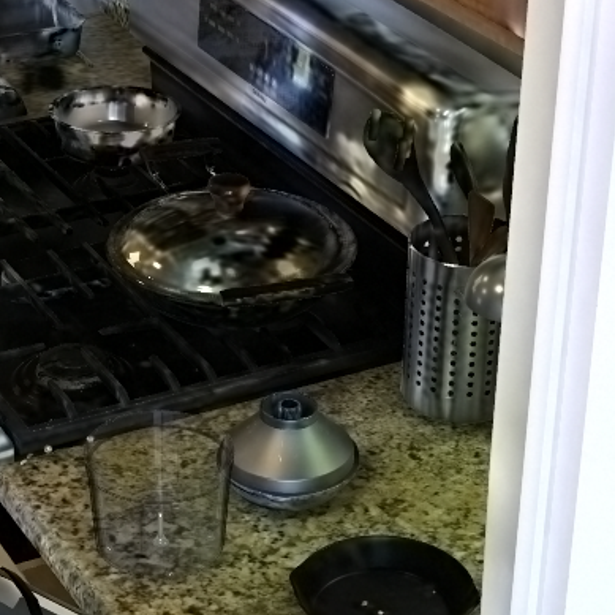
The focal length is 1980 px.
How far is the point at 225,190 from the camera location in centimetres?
212.0

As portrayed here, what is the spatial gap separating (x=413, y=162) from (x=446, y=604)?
0.481m

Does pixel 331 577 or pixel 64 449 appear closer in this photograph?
pixel 331 577

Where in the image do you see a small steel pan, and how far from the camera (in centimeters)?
[116,122], 261.7 centimeters

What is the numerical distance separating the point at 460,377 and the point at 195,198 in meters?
0.390

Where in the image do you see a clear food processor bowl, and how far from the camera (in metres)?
(165, 460), 1.851 metres

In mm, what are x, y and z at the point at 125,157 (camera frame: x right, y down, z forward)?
(-228, -189, 2487)

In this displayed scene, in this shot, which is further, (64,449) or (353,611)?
(64,449)

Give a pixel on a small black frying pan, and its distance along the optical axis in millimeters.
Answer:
(399, 577), 1783 millimeters

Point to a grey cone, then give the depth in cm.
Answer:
(271, 464), 185.8 cm

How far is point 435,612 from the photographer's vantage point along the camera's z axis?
173.8cm

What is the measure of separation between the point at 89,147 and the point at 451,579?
936mm

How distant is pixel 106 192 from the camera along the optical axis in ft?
8.026

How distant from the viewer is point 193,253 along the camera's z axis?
2094 millimetres

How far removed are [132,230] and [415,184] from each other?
338mm

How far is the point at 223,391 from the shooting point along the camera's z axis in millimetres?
2047

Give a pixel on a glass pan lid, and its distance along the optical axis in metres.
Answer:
[179, 256], 2.094 metres

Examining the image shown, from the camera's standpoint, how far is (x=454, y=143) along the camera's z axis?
199.5cm

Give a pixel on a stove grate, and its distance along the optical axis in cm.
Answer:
(21, 432), 195.9 cm

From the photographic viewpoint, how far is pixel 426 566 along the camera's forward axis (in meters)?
1.779

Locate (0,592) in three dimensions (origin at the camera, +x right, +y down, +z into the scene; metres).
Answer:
(-0.187, 0.174, 1.205)

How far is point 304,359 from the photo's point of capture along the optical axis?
2.107 m
